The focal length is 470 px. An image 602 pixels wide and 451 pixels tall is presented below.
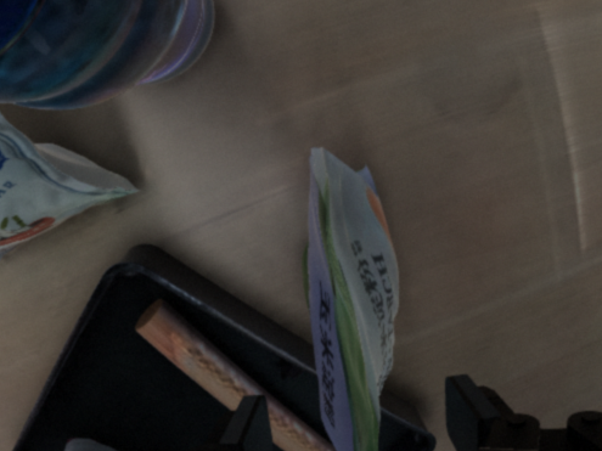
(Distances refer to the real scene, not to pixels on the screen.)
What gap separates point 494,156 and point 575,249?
4.31 inches

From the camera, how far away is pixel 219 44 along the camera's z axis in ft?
0.81

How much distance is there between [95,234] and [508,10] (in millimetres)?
296

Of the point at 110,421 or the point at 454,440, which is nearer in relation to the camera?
the point at 454,440

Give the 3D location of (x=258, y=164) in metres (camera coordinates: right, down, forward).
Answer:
(-0.025, -0.036, 0.275)

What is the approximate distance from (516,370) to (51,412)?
396mm

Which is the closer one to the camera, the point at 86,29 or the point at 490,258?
the point at 86,29

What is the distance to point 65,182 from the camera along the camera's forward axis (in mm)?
191

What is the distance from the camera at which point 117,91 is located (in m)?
0.13

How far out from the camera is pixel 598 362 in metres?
0.36

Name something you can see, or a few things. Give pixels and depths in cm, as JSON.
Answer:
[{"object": "wooden rolling pin", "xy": [168, 330], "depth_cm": 27.7}, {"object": "blue bottle", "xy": [153, 0], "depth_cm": 10.7}]

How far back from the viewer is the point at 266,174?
0.911ft

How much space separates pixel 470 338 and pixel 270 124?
218 mm

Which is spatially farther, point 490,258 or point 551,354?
point 551,354

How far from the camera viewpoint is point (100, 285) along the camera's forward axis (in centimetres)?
25.3

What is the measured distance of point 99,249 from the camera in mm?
287

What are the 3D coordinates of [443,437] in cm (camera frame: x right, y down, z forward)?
(12.8, 19.0, 37.5)

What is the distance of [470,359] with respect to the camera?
343 millimetres
